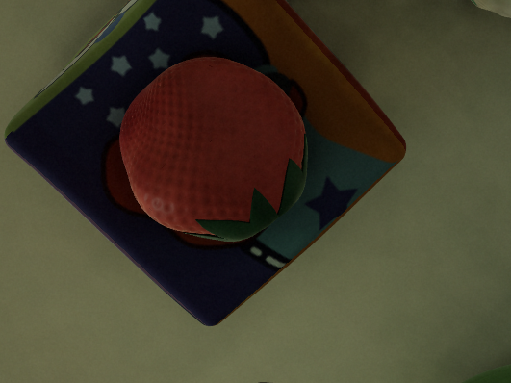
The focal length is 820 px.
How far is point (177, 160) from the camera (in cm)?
18.4
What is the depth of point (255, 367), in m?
0.329
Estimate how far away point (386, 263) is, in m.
0.323
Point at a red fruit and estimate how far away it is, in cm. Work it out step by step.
Location: (223, 153)
Edge pixels: (155, 78), (271, 223)
Size in pixels = sqrt((271 - 155)^2 + (223 - 78)^2) = 186 px
Real size ≈ 4.3 cm
Distance = focal length * real size / size in pixels = 820 * 4.3 / 186 = 19.0 cm
